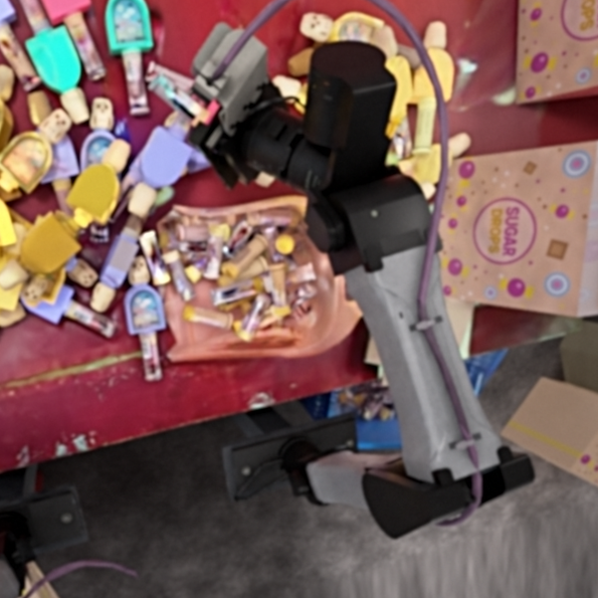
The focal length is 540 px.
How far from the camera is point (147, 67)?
70.4cm

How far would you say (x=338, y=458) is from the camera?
0.69 meters

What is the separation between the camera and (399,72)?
2.566 ft

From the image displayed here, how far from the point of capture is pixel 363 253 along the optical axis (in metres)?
0.45

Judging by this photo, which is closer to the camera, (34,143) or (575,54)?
(34,143)

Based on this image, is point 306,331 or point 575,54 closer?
point 306,331

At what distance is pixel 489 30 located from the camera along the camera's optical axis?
90.0 centimetres

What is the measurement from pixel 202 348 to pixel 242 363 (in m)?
0.07

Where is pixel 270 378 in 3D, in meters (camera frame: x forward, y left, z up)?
(0.842, 0.051, -0.125)

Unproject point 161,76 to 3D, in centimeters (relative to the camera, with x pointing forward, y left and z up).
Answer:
(58.4, 15.2, 23.2)

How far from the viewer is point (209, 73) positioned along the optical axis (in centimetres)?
43.4

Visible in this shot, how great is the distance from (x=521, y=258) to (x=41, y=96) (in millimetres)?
646

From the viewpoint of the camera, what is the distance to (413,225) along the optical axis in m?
0.46

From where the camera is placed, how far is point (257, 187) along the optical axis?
789mm

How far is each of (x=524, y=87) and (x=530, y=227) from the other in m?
0.25

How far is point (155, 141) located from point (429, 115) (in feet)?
1.28

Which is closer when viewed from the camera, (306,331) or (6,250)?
(6,250)
